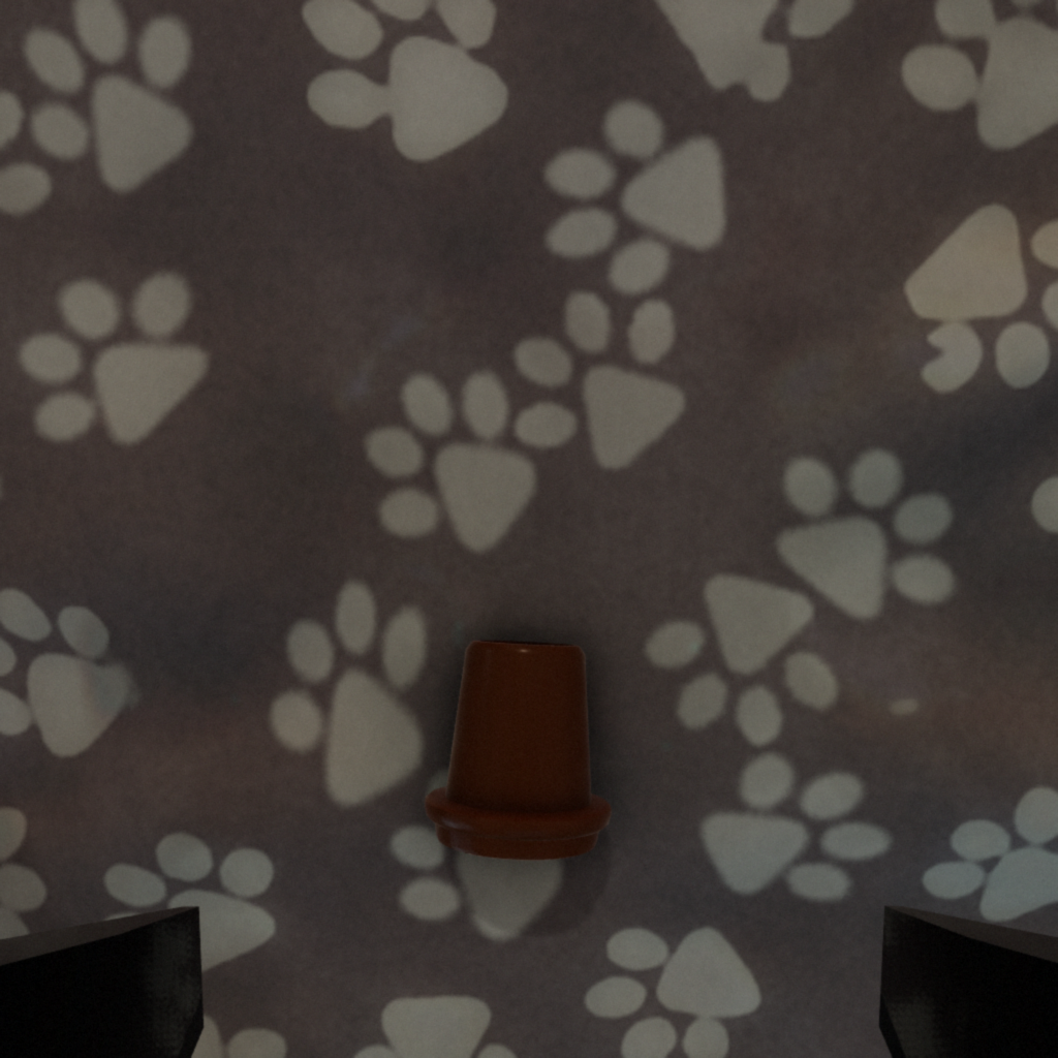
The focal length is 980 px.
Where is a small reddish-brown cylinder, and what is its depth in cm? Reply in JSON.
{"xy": [533, 686], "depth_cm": 15.3}
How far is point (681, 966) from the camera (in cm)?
18.1
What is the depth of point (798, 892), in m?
0.176
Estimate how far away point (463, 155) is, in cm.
16.0
